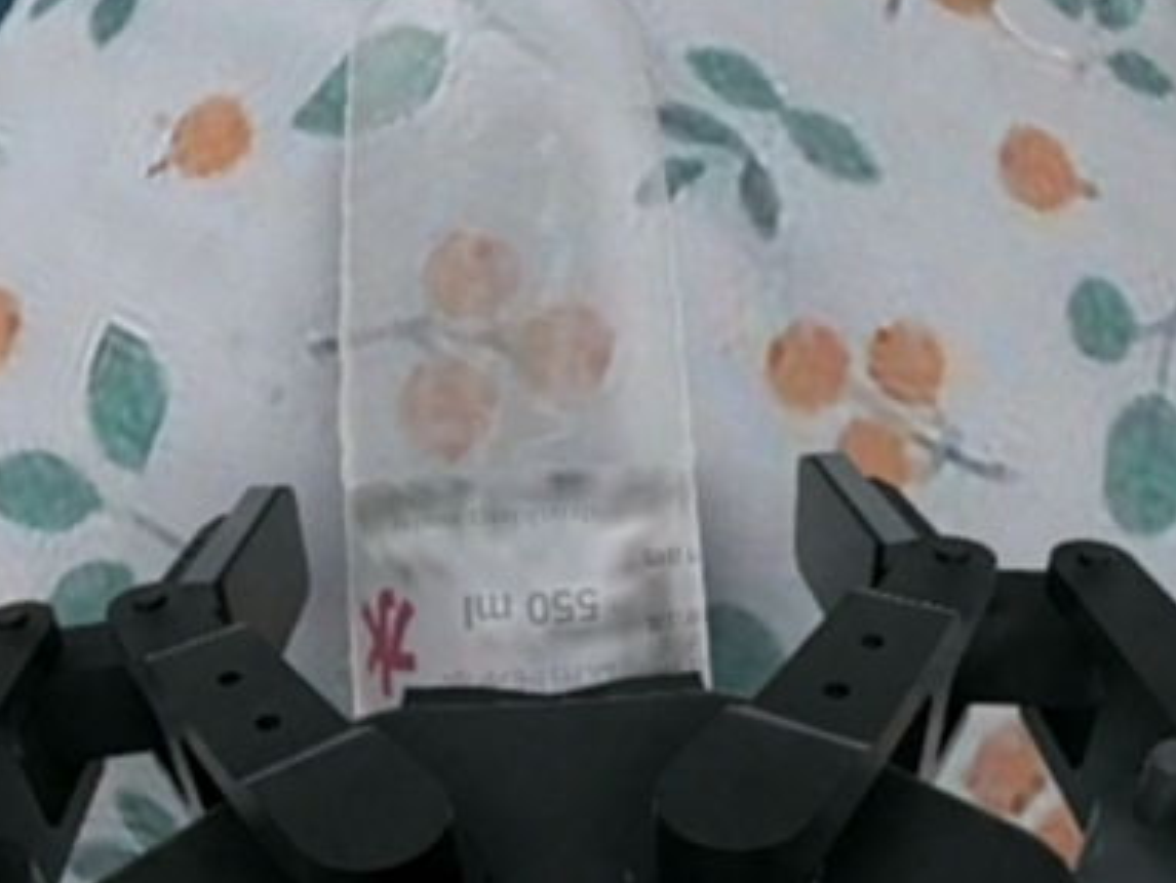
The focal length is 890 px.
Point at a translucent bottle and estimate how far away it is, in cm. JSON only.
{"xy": [518, 296], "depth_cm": 13.1}
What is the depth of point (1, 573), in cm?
18.0
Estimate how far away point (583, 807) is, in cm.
6.8
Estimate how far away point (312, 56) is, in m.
0.216
